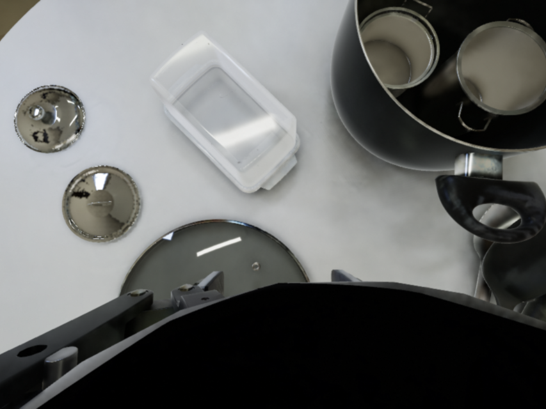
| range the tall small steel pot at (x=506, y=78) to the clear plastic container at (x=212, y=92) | 33.9 cm |
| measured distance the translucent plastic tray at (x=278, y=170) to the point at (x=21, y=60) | 37.8 cm |
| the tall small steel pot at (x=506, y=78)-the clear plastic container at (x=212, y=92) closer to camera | the clear plastic container |
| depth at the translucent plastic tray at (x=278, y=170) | 25.1 cm |
